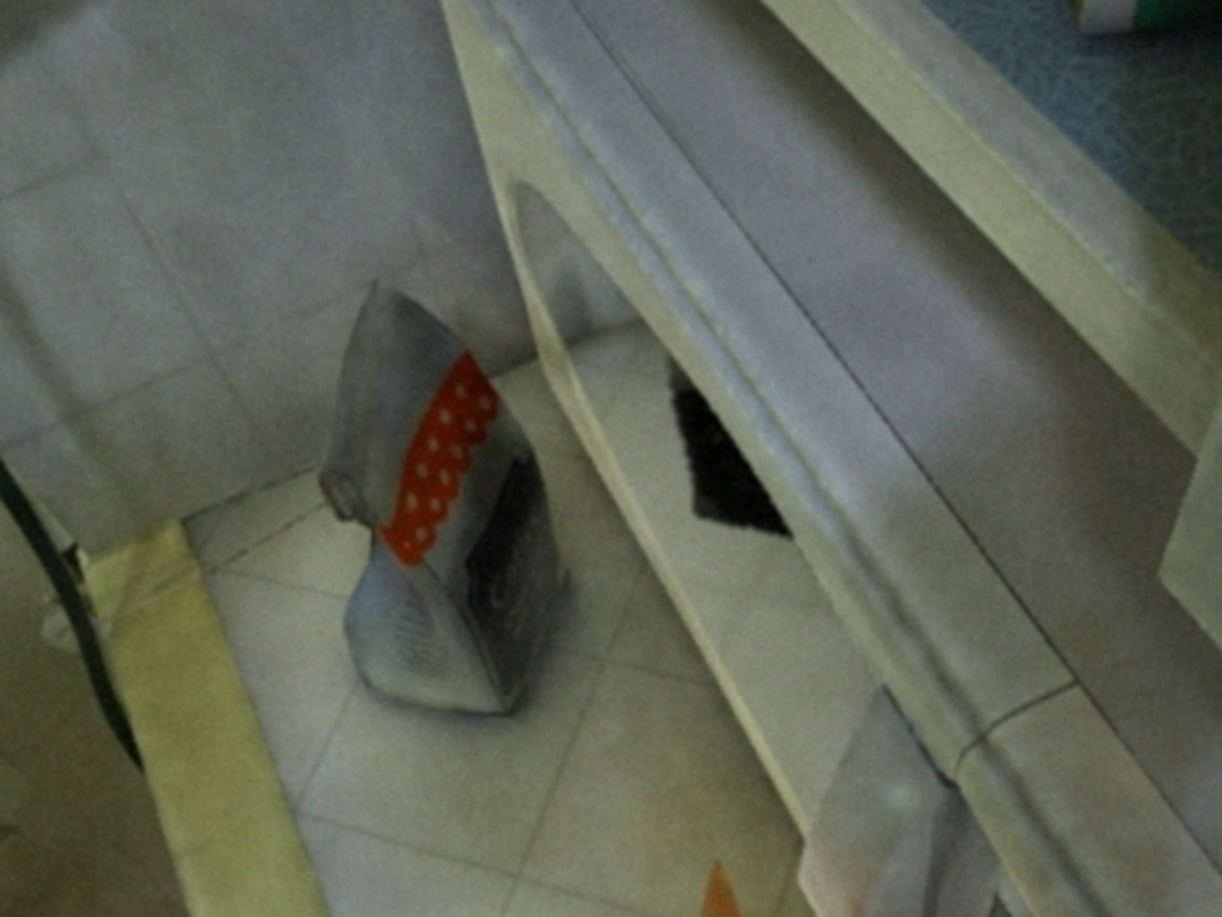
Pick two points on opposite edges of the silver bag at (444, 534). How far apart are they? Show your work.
Real size: about 18.1 cm
Edge pixels: (405, 295), (474, 713)
Apparent size = sqrt((474 - 405)^2 + (713 - 295)^2) = 424 px
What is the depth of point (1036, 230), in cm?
22.6
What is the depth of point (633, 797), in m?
0.57
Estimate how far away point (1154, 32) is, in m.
0.24
